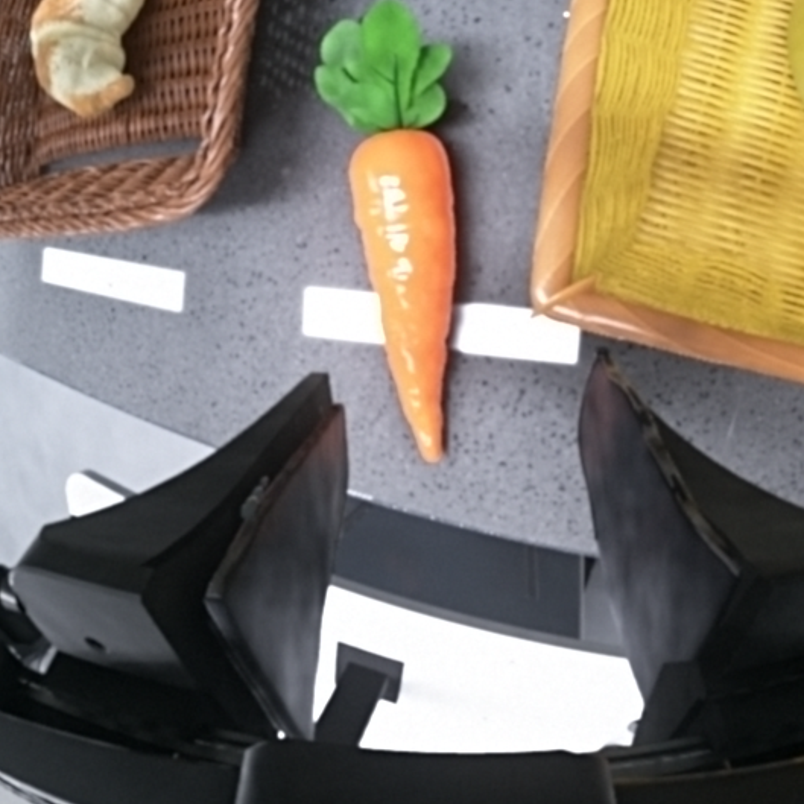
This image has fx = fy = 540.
**Question:** State whether the brown wicker basket at [119, 201] appears left or right of the gripper.
**Answer:** left

**Question:** do i go right to grab the toy carrot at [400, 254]? Reply YES or NO.
**Answer:** NO

**Question:** How far are the pincers' tips from pixel [424, 149]? (Unit: mm)
**Answer:** 116

**Question:** Relative to my gripper, is the yellow wicker basket at [611, 260] on the left or the right?
**Answer:** right

**Question:** What vertical jog, in the gripper's frame, puts the fingertips in line with the brown wicker basket at [119, 201]? (Unit: mm)
**Answer:** up by 34

